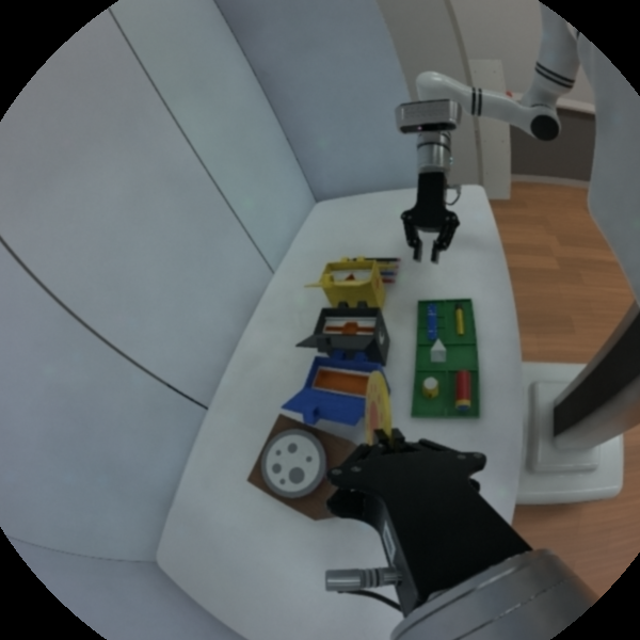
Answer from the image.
Q1. Compute the depth of the grey disc located at (291, 469) in camera coordinates. (in centimeters) Number only.
A1. 29.4

Q2. Which one is deeper in the image, the yellow disc located at (379, 401) or the blue box located at (342, 378)?
A2. blue box

Q3. Compute the depth of the green compartment tray located at (464, 350) in camera coordinates. (in centimeters) Number only.
A3. 40.3

Q4. What's the distance to the red cylinder located at (462, 379) from the camera position? (in centimeters) Number only.
A4. 35.5

